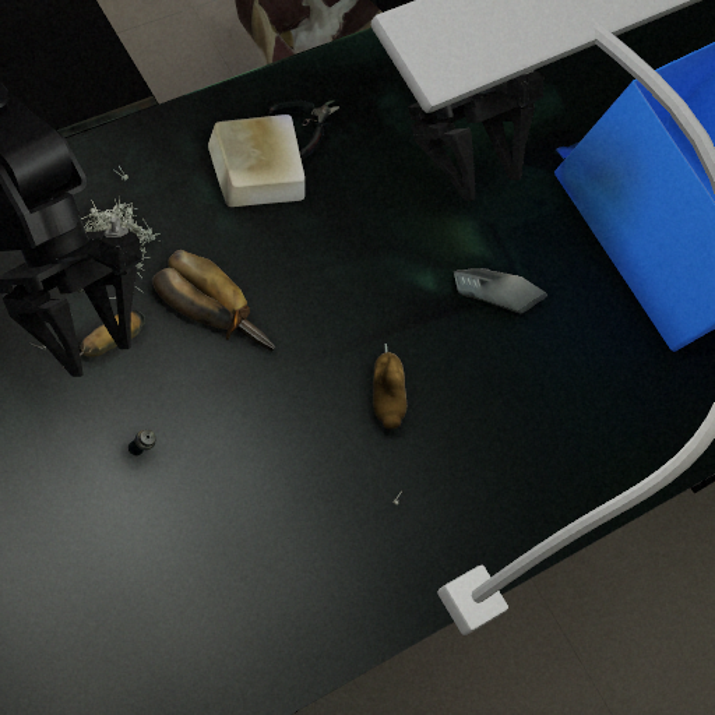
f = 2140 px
Operator: What distance separates the black handled pliers near (295, 108) from the camera? (in m) Return JSON.
Robot: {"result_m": 2.15}
Operator: Measure the straight-line distance from the black handled pliers near (295, 108) to the white square box near (240, 168). (in m) Return JSON.
Robot: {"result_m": 0.12}
Operator: For this image, determine the depth of the small grey angular block near (521, 300). (in m) Return JSON.
Robot: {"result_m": 2.16}
